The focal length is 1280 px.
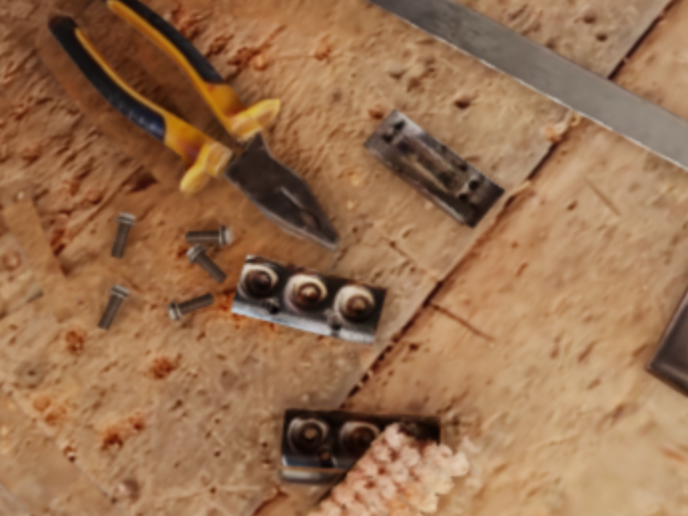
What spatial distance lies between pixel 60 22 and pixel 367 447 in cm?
31.7

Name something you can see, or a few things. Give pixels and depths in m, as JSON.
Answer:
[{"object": "yellow black pliers", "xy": [260, 180], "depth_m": 0.750}, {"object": "metal plate", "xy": [288, 289], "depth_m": 0.740}]

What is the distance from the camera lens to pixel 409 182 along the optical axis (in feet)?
2.488

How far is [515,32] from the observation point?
79.0 cm

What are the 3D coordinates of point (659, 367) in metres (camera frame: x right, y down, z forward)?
(0.178, 0.062, 0.713)

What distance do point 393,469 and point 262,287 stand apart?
0.136 metres

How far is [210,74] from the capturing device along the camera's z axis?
76.9cm

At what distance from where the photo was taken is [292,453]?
0.714 meters

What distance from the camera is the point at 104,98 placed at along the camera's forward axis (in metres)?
0.774

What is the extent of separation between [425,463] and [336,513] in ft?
0.180

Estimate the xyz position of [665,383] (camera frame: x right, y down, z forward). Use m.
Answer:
(0.183, 0.072, 0.720)

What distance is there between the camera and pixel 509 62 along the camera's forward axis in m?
0.782

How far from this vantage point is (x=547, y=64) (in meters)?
0.781

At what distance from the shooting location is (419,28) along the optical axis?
79.3cm
